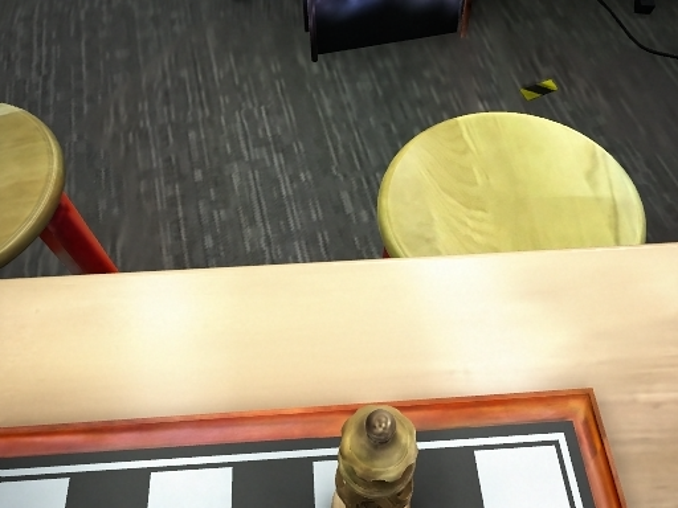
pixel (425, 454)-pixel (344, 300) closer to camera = Pixel (425, 454)
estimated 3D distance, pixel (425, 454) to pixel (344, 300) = 107 mm
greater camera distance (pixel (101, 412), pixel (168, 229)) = Pixel (168, 229)
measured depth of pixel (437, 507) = 302 mm
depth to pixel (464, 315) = 380 mm
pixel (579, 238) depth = 783 mm
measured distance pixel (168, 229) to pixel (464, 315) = 1367 mm
